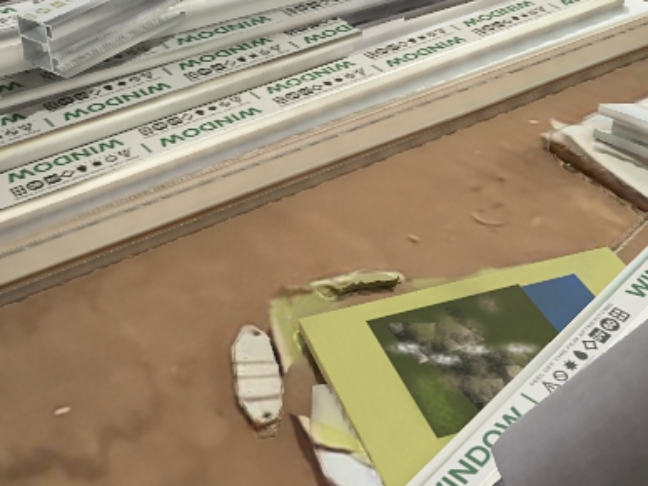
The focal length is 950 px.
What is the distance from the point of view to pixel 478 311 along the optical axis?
790mm

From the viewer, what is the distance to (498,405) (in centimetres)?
65.2

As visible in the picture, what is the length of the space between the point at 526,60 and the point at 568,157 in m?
0.148

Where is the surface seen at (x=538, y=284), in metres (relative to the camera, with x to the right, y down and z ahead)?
(0.185, 0.036, 0.819)

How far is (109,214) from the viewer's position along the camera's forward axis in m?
0.844

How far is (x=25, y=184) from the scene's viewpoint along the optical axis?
0.812m

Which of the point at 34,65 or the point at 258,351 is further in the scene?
the point at 34,65

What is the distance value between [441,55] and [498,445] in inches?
29.05

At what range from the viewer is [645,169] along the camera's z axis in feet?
3.151

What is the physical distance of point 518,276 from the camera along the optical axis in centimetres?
82.8

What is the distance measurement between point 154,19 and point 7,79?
0.157 m

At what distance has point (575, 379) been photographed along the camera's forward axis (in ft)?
1.090

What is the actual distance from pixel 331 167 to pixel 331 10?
180mm

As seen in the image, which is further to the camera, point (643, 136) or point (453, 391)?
point (643, 136)

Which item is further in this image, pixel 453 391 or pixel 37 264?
pixel 37 264

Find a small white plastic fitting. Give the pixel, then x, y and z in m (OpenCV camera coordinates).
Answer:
[264,410], at (-0.044, 0.123, 0.698)

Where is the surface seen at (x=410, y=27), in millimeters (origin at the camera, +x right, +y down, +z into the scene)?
(101, -254, 1129)

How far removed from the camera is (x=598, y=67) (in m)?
1.176
